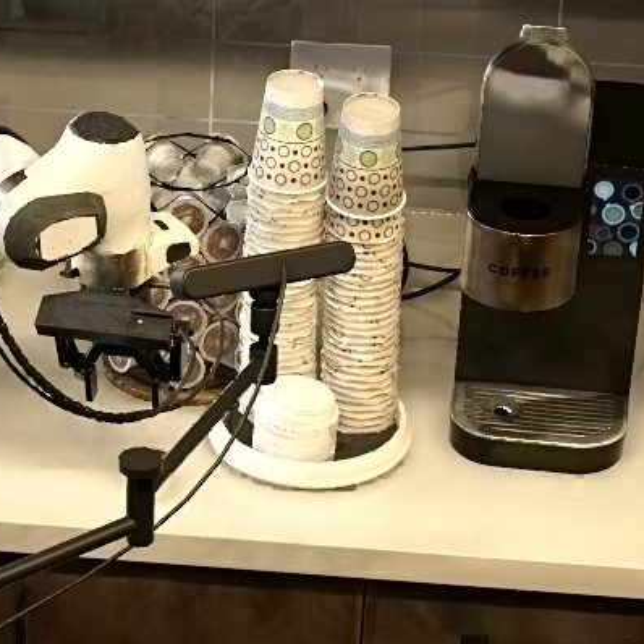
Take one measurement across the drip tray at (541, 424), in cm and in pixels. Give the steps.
Actual size ≈ 20.0 cm
Edges: (449, 406), (627, 424)
Size in pixels = √((627 - 449)² + (424 - 406)²) = 179 px
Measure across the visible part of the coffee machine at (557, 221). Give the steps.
Actual size ≈ 39.9 cm
Edges: (537, 386), (579, 50)
Size in pixels = √((579 - 537)² + (386 - 50)²) = 339 px
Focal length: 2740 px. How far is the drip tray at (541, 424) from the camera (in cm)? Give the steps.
Depth = focal length · actual size / size in pixels = 2740 · 20.0 / 179 = 306.1 cm
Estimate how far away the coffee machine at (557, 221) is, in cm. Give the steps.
Depth = focal length · actual size / size in pixels = 2740 · 39.9 / 339 = 322.5 cm
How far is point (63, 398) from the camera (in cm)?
262.0
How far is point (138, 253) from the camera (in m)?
2.80
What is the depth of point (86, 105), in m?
3.37
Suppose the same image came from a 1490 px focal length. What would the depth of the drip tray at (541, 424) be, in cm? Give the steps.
Depth = focal length · actual size / size in pixels = 1490 · 20.0 / 179 = 166.5 cm
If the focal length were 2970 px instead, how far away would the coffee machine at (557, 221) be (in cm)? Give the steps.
Depth = focal length · actual size / size in pixels = 2970 · 39.9 / 339 = 349.6 cm
